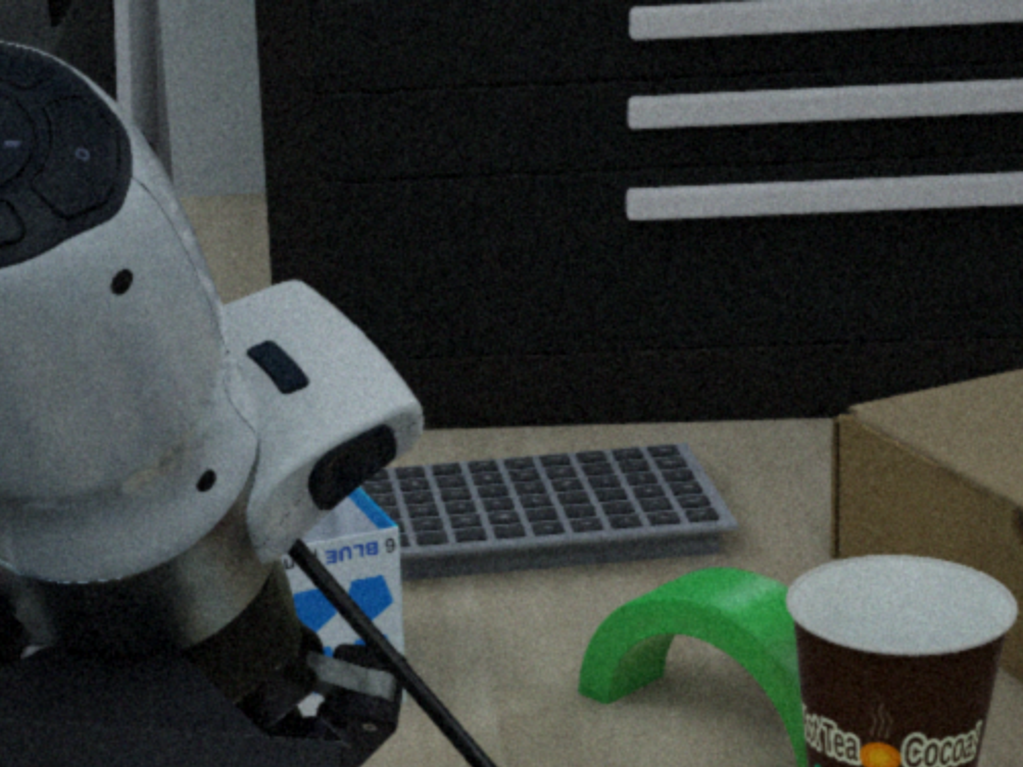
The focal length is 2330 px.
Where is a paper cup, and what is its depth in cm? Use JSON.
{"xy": [942, 629], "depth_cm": 97.4}
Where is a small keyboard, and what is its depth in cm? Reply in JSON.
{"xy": [648, 506], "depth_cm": 124.8}
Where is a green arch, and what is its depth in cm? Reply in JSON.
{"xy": [748, 610], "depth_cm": 102.2}
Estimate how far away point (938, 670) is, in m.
0.904
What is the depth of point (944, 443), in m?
1.141
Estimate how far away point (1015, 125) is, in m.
1.327
